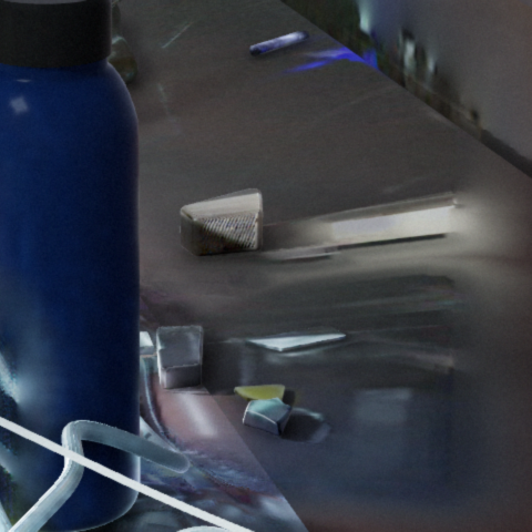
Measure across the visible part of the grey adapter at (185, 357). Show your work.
Real size: about 2.5 cm
Endpoints: (157, 357), (201, 357)
Size in the image = 201 - 157 = 44 px
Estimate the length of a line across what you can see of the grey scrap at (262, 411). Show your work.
Real size: about 2.4 cm
Endpoints: (247, 406), (288, 420)
Size in the image = sqrt((288 - 247)^2 + (420 - 406)^2) = 43 px
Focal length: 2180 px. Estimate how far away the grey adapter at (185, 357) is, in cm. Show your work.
Depth = focal length * real size / size in the image = 2180 * 2.5 / 44 = 123.9 cm
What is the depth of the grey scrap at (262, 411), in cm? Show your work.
Depth = focal length * real size / size in the image = 2180 * 2.4 / 43 = 121.7 cm
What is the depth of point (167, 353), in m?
1.230
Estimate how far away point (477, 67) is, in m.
1.751
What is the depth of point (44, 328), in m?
1.001
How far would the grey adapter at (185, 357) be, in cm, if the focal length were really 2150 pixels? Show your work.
Depth = focal length * real size / size in the image = 2150 * 2.5 / 44 = 122.2 cm
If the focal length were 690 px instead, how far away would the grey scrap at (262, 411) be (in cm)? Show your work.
Depth = focal length * real size / size in the image = 690 * 2.4 / 43 = 38.5 cm
